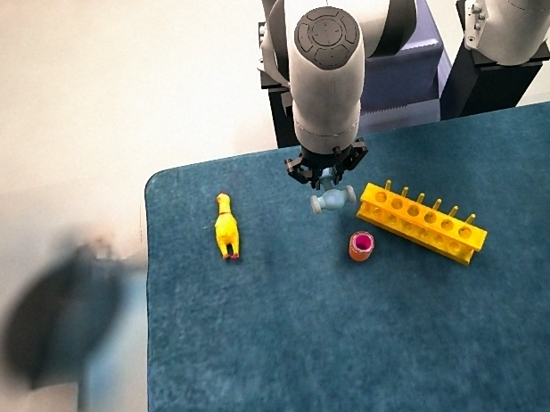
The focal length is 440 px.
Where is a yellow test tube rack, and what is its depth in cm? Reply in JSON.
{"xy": [438, 235], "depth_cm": 86.1}
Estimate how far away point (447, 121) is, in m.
0.973
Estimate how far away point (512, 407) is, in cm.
74.6
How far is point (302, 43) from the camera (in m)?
0.457
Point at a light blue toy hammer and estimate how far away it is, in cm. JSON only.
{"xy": [333, 196], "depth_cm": 73.4}
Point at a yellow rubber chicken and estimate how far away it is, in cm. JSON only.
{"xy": [227, 225], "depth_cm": 89.3}
